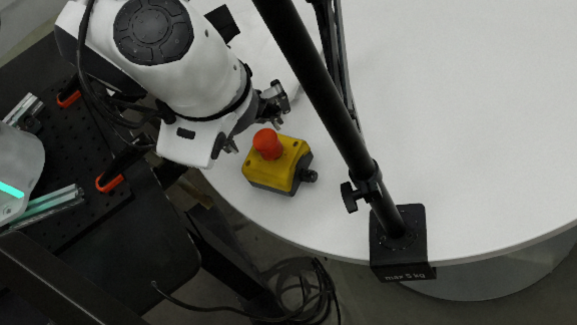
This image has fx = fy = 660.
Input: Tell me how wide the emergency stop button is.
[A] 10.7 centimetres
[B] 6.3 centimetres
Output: [A] 10.7 centimetres
